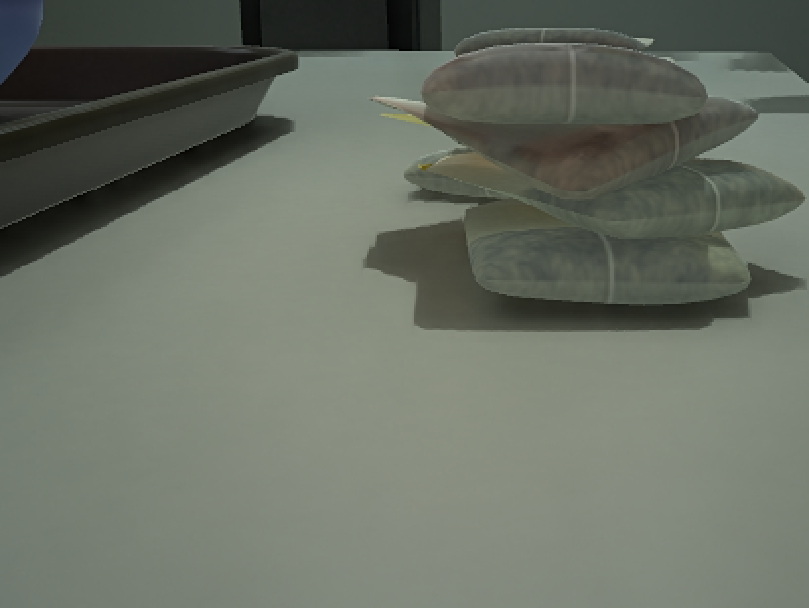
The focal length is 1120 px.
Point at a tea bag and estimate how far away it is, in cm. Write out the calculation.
Position in the image: (541, 247)
Endpoints: (465, 239), (747, 285)
Apparent span = √((747 − 465)² + (285 − 239)²) = 286 px
Actual span ≈ 4.2 cm
Distance from the camera = focal length × actual span / apparent span = 1120 × 4.2 / 286 = 16.4 cm
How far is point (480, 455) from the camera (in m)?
0.107
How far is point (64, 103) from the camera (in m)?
0.368
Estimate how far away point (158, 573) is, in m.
0.086
